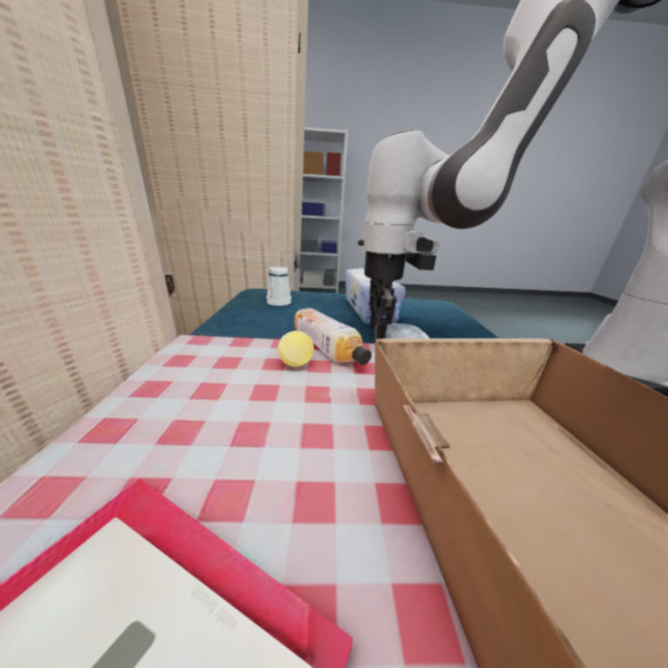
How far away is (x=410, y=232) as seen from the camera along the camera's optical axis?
443mm

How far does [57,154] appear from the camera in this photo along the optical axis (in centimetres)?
36.1

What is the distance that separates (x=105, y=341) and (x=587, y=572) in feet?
2.22

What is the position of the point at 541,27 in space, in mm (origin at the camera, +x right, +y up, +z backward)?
(240, 354, -305)

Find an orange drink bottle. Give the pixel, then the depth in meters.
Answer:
(317,330), 0.508 meters

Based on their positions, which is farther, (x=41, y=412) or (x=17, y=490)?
(x=41, y=412)

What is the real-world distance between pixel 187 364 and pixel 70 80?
0.42m

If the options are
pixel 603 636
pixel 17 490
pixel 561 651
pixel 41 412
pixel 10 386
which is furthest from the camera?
pixel 41 412

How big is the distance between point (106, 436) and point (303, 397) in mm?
237

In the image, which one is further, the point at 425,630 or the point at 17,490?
the point at 17,490

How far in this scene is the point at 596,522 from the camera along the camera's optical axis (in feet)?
0.81

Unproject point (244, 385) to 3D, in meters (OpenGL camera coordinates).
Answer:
(-0.139, -0.081, -0.411)

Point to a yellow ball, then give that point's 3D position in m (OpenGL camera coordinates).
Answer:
(301, 348), at (-0.054, -0.024, -0.436)

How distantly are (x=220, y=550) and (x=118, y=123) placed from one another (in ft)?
1.95

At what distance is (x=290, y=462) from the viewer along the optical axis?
0.29m

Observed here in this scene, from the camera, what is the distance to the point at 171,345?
20.25 inches

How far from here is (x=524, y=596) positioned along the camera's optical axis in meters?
0.12

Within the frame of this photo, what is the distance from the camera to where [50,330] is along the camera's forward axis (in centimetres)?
39.0

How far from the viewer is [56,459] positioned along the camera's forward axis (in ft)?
0.91
